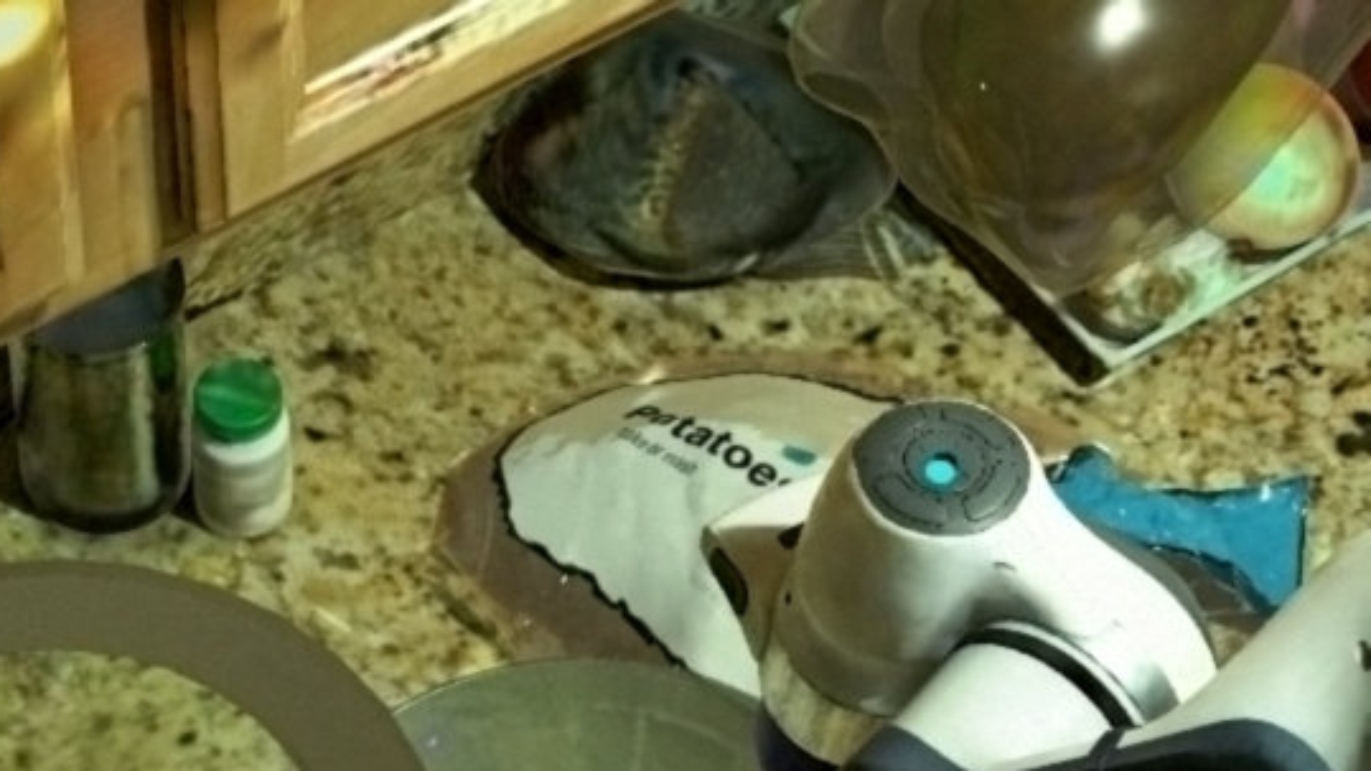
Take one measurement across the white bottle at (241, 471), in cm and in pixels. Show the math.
Actual size ≈ 4.6 cm
Endpoints: (193, 474), (292, 469)
Apparent size = √((292 − 193)² + (474 − 469)²) = 99 px
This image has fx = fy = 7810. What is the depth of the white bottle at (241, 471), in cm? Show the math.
Depth = focal length × actual size / apparent size = 7810 × 4.6 / 99 = 362.9 cm
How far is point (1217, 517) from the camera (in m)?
3.671
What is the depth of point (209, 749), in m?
3.627
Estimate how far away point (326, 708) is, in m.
1.788
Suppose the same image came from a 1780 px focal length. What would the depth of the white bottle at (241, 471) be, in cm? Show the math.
Depth = focal length × actual size / apparent size = 1780 × 4.6 / 99 = 82.7 cm
